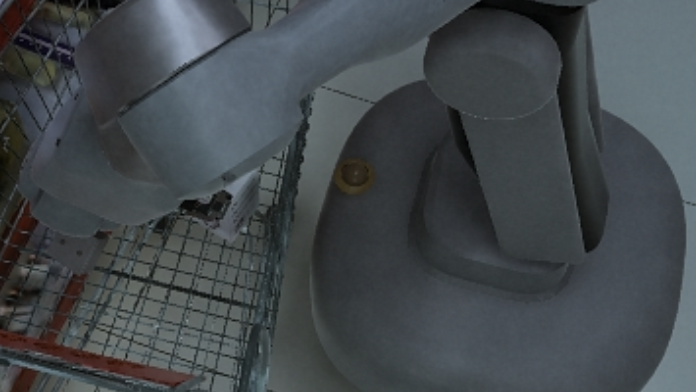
At what distance from the camera does pixel x=624, y=185 appear (metres)? 1.68 meters
I want to know how far pixel x=620, y=177 is from the camera. Measure in metres. 1.69 meters
How far does pixel x=426, y=320 lie from the point of view of this shot (metres)? 1.55 meters
Would you say pixel x=395, y=12 is behind pixel x=397, y=214, depth-wise, from the camera's view? Nope
Where along the depth axis is pixel x=481, y=261, counting from the camera (metres)? 1.52 meters
From where this photo was taken, how far away is pixel x=553, y=324 (metres)? 1.56 meters
Pixel x=426, y=320 from pixel x=624, y=185, distance (metres)? 0.39 meters
